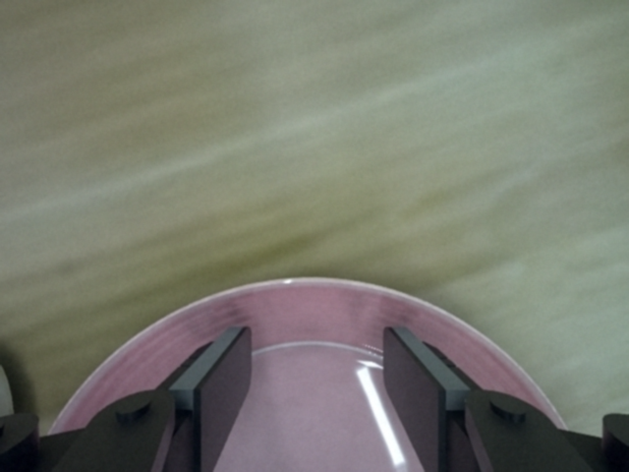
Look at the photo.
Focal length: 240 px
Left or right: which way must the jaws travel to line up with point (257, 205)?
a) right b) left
b
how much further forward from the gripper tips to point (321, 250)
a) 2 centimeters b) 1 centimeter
a
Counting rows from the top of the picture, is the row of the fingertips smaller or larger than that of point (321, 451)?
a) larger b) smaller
b
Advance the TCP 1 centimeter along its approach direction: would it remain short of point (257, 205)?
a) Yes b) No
a
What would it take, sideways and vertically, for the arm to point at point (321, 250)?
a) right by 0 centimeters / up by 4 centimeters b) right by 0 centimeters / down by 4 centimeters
a
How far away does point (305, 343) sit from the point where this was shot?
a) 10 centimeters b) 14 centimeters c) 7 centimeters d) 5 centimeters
a
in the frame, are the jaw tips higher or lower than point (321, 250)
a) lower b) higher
a
